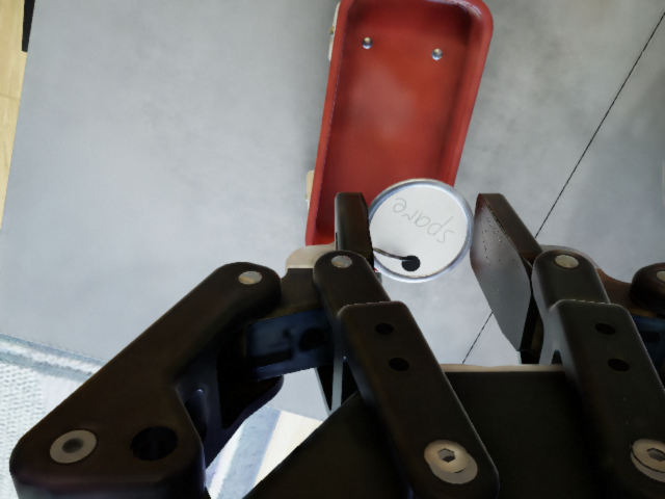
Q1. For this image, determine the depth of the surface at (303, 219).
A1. 272 millimetres

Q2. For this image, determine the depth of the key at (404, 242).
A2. 173 millimetres

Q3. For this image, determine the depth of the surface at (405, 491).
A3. 75 millimetres

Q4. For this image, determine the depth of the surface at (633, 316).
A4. 121 millimetres

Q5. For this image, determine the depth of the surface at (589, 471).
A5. 81 millimetres

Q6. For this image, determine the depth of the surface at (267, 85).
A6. 245 millimetres

